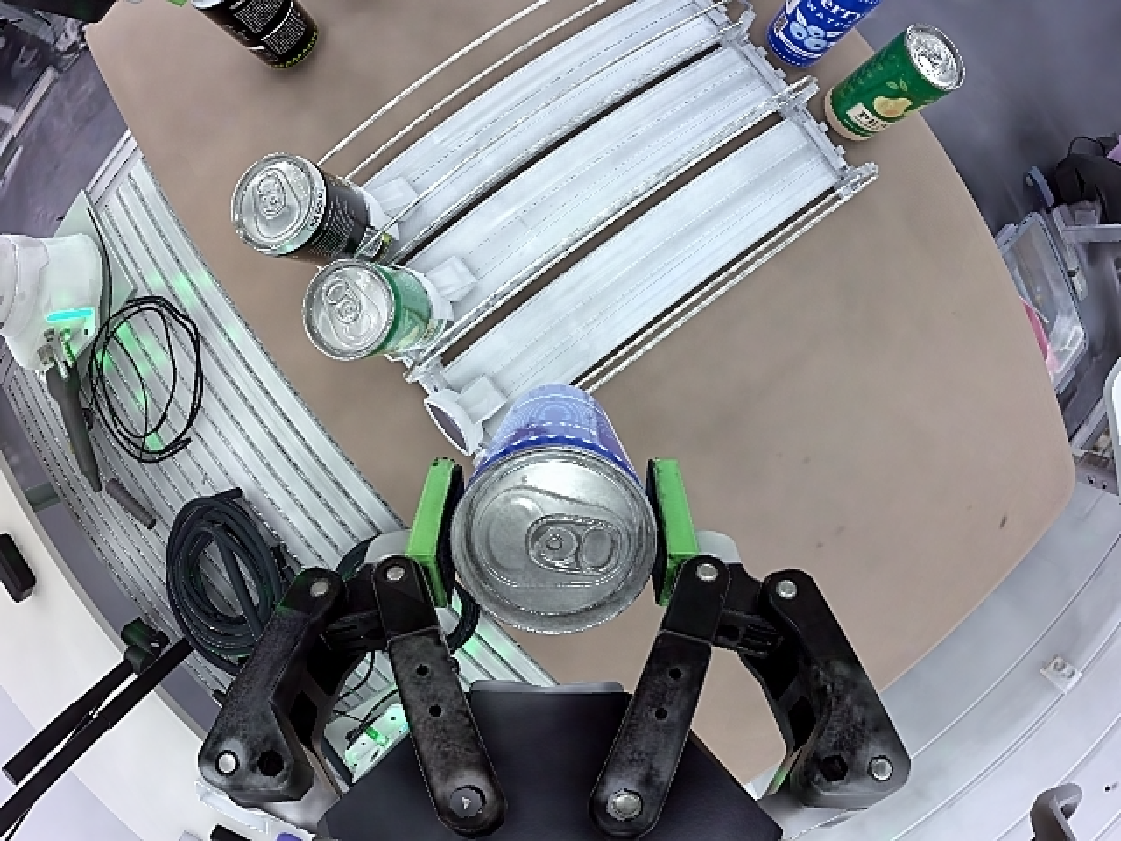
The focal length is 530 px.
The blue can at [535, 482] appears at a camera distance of 0.13 meters.
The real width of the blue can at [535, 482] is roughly 0.05 meters.
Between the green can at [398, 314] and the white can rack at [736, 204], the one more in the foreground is the green can.
